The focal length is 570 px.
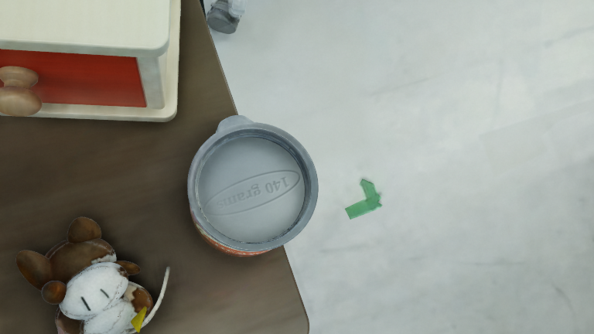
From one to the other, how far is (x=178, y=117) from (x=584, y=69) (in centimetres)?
117.5

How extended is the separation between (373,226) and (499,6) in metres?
0.579

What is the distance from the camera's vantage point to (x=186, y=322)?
1.043 ft

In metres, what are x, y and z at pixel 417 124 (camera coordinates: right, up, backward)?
(0.244, 0.087, -1.155)

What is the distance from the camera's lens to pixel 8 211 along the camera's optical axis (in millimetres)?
314

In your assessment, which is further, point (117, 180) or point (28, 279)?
point (117, 180)

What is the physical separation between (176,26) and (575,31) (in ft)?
3.888

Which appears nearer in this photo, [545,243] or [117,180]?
[117,180]

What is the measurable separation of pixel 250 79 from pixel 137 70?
83.9 centimetres

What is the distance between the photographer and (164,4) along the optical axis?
0.786 feet

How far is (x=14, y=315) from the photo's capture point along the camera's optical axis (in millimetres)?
303

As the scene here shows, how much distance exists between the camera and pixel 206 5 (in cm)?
112.1

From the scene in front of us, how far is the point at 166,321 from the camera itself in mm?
316

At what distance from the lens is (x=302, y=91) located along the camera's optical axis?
1122mm

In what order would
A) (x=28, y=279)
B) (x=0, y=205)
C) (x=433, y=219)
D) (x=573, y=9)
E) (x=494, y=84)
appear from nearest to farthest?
(x=28, y=279) < (x=0, y=205) < (x=433, y=219) < (x=494, y=84) < (x=573, y=9)

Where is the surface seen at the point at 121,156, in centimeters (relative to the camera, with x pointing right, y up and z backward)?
(-10.3, 0.6, -33.2)

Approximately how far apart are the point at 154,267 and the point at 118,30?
143mm

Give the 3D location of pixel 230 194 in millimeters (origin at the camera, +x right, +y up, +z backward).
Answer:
(-34, -14, -291)

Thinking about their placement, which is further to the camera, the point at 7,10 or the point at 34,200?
the point at 34,200

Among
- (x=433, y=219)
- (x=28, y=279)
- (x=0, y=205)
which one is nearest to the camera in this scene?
(x=28, y=279)

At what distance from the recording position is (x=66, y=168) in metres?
0.325

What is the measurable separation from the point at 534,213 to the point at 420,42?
0.425 m

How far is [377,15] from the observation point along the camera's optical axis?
1.190m
